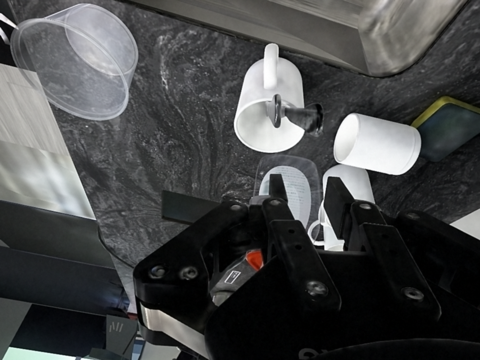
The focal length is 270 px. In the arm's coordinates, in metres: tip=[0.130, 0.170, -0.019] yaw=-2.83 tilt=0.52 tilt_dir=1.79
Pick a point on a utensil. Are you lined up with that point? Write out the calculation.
Utensil: pixel (273, 112)
Going straight down, the gripper lands at: (302, 127)
Error right in the picture: about -0.024 m
Error up in the picture: about 0.030 m
Picture right, in the arm's axes = (cos(yaw), sin(yaw)) = (cos(-2.83), sin(-2.83)) = (-0.952, -0.307)
Picture up, in the arm's axes = (-sin(yaw), cos(yaw)) = (0.307, -0.952)
Move = error right * picture right + error up * picture up = -0.024 * (-0.952, -0.307) + 0.030 * (0.307, -0.952) = (0.032, -0.021) m
Goal = tip + move = (0.130, 0.170) + (0.032, -0.021) = (0.162, 0.149) m
Length of the move = sqrt(0.032^2 + (-0.021)^2) = 0.038 m
Lined up (within 0.02 m)? 0.038 >= 0.02, so no
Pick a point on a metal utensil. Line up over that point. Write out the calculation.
Metal utensil: pixel (303, 119)
Going straight down, the gripper lands at: (302, 127)
Error right in the picture: about -0.002 m
Error up in the picture: about 0.012 m
Picture right, in the arm's axes = (cos(yaw), sin(yaw)) = (cos(-2.83), sin(-2.83)) = (-0.952, -0.307)
Picture up, in the arm's axes = (-sin(yaw), cos(yaw)) = (0.307, -0.952)
Move = error right * picture right + error up * picture up = -0.002 * (-0.952, -0.307) + 0.012 * (0.307, -0.952) = (0.006, -0.011) m
Goal = tip + move = (0.130, 0.170) + (0.006, -0.011) = (0.136, 0.159) m
Length of the move = sqrt(0.006^2 + (-0.011)^2) = 0.013 m
Already lined up (within 0.02 m)? 0.013 < 0.02, so yes
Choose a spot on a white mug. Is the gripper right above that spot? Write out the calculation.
White mug: pixel (385, 156)
Going straight down, the gripper lands at: (302, 127)
Error right in the picture: about 0.125 m
Error up in the picture: about -0.119 m
Picture right, in the arm's axes = (cos(yaw), sin(yaw)) = (cos(-2.83), sin(-2.83)) = (-0.952, -0.307)
Picture up, in the arm's axes = (-sin(yaw), cos(yaw)) = (0.307, -0.952)
Move = error right * picture right + error up * picture up = 0.125 * (-0.952, -0.307) + (-0.119) * (0.307, -0.952) = (-0.156, 0.075) m
Goal = tip + move = (0.130, 0.170) + (-0.156, 0.075) = (-0.026, 0.245) m
Length of the move = sqrt((-0.156)^2 + 0.075^2) = 0.173 m
Lined up (within 0.02 m)? 0.173 >= 0.02, so no
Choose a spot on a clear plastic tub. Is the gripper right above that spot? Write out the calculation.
Clear plastic tub: pixel (79, 41)
Going straight down, the gripper lands at: (302, 127)
Error right in the picture: about -0.268 m
Error up in the picture: about -0.024 m (measured in the arm's xy plane; from this camera angle, the point appears above the landing spot)
Picture right, in the arm's axes = (cos(yaw), sin(yaw)) = (cos(-2.83), sin(-2.83)) = (-0.952, -0.307)
Picture up, in the arm's axes = (-sin(yaw), cos(yaw)) = (0.307, -0.952)
Move = error right * picture right + error up * picture up = -0.268 * (-0.952, -0.307) + (-0.024) * (0.307, -0.952) = (0.248, 0.105) m
Goal = tip + move = (0.130, 0.170) + (0.248, 0.105) = (0.378, 0.275) m
Length of the move = sqrt(0.248^2 + 0.105^2) = 0.269 m
Lined up (within 0.02 m)? 0.269 >= 0.02, so no
